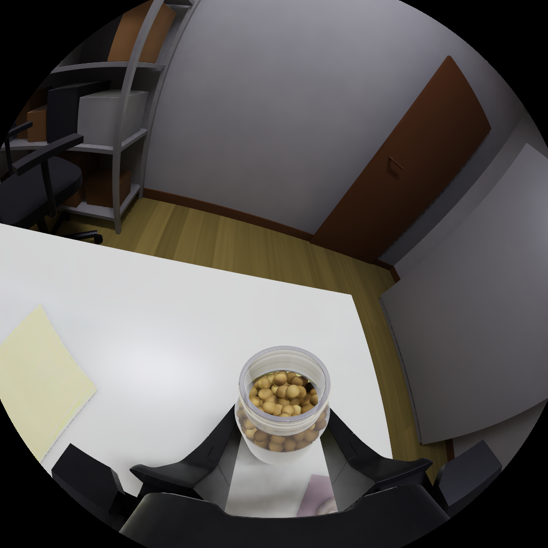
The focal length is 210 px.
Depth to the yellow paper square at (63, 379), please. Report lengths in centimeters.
10.1 cm
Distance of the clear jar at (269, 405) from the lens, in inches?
3.2 in
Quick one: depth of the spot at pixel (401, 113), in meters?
0.914 m
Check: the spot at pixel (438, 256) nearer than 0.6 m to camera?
no
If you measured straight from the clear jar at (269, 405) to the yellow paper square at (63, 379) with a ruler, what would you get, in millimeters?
196 mm
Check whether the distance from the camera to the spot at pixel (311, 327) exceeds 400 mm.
no
